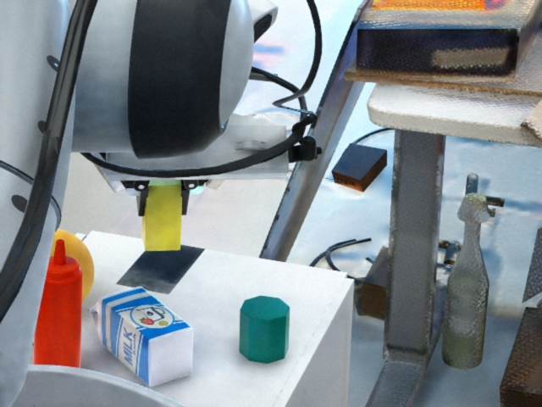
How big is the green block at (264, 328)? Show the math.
Real span ≈ 5.3 cm
Edges: (263, 362), (265, 296)
Span in the image = √((265 - 263)² + (362 - 296)²) = 66 px
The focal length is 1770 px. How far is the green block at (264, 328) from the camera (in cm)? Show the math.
Distance = focal length × real span / span in the image = 1770 × 5.3 / 66 = 142.1 cm
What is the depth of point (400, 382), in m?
2.838
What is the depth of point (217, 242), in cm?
336.1
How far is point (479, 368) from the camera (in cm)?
297.2
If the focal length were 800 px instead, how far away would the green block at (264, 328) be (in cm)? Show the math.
Distance = focal length × real span / span in the image = 800 × 5.3 / 66 = 64.2 cm
